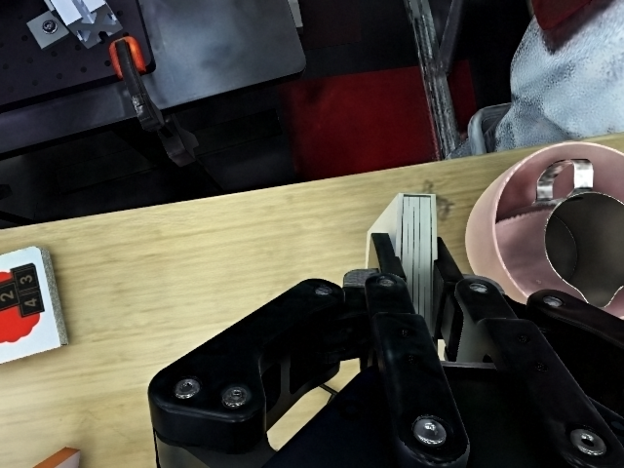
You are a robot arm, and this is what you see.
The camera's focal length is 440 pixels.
[INFO] farther from camera (the spot at (614, 18) vs the spot at (374, 137)): The spot at (374, 137)
[INFO] the spot at (514, 27) distance from lens: 122.6 centimeters
[INFO] range the spot at (346, 139) to the spot at (614, 18): 77.8 centimeters
[INFO] measured distance the spot at (374, 137) to the spot at (514, 27): 50.4 centimeters
[INFO] camera depth of the spot at (280, 190): 39.8 centimeters
